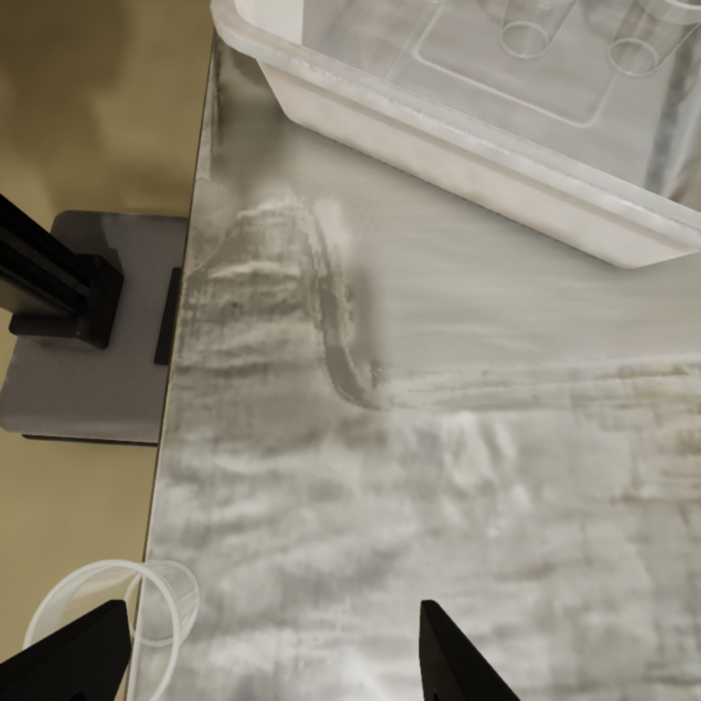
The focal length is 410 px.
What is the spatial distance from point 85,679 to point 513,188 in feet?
0.713

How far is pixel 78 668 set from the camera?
7.0cm

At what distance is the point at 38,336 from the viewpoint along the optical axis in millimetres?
697

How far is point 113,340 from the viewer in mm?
773

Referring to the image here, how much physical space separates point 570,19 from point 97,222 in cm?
88.6

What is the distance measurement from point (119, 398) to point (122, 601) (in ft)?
2.485

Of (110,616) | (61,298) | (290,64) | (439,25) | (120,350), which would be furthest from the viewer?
(120,350)

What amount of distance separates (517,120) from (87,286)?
731 mm

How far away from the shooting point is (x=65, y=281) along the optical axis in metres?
0.651

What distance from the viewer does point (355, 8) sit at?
263 millimetres

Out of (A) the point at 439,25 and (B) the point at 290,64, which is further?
(A) the point at 439,25

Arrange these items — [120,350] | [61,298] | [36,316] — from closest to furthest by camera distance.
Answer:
[61,298] < [36,316] < [120,350]

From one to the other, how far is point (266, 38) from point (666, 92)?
23.9cm

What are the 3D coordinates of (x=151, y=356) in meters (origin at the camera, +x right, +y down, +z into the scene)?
(-0.371, 0.011, 0.766)

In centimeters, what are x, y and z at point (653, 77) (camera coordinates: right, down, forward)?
(18.5, -16.7, 25.0)

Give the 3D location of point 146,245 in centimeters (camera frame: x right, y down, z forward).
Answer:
(-41.5, -21.4, 83.2)

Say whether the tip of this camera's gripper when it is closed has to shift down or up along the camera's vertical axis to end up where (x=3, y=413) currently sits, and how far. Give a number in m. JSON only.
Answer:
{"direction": "down", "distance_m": 0.054}

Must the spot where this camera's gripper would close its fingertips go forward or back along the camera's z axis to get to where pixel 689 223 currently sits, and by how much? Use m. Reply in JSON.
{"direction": "forward", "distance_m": 0.064}

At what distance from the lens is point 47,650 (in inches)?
2.57

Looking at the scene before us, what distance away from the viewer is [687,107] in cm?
23.4

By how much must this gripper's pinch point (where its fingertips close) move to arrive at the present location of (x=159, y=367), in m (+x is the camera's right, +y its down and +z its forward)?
(-0.339, -0.027, 0.673)

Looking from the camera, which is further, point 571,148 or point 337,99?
point 571,148

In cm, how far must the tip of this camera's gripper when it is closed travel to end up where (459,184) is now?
20.3

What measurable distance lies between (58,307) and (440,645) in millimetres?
767

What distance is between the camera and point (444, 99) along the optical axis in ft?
0.797

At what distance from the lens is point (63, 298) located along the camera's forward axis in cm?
64.1
